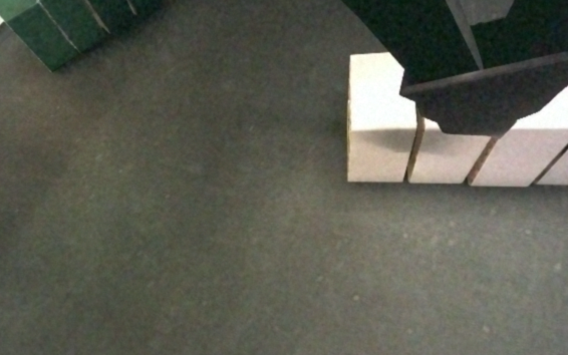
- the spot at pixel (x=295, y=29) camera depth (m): 0.206
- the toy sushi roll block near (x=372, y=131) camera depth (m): 0.117
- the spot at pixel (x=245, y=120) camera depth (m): 0.175
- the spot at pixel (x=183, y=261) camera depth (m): 0.141
